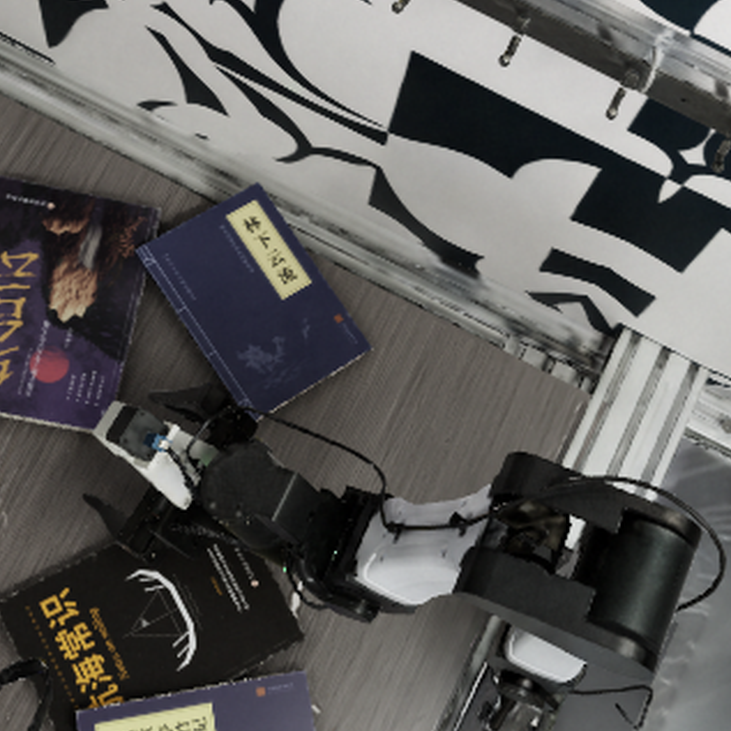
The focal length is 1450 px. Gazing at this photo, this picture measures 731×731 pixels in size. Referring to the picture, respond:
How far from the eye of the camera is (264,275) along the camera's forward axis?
128.7 cm

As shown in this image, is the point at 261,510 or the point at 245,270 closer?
the point at 261,510

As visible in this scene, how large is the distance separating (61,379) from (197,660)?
264 mm

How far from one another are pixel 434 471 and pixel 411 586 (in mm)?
295

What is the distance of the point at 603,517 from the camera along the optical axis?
834mm

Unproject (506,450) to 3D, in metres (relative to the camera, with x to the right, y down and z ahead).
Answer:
(0.125, 0.076, 1.281)

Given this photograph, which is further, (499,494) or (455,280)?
(455,280)

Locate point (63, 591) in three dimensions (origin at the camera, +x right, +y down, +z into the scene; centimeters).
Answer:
(-24.4, 18.3, 119.2)

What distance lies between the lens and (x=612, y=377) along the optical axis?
130.8 centimetres

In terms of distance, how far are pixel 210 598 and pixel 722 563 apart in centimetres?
50.4

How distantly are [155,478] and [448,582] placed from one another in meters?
0.27

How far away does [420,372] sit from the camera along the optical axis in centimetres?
129.3

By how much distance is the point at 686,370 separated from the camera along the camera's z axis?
1318 mm

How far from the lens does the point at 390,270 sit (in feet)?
4.45

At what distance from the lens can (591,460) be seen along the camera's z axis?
128.4 cm

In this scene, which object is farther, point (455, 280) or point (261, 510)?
point (455, 280)

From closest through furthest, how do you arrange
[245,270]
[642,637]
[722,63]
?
[642,637], [722,63], [245,270]

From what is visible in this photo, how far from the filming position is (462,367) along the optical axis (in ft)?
4.26

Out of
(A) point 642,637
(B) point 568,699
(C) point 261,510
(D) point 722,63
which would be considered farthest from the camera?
(B) point 568,699

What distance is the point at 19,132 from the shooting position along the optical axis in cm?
131.7

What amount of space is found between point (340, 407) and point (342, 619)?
18.5cm

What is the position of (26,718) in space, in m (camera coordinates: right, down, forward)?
(-0.270, 0.281, 1.174)

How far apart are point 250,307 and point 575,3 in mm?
475
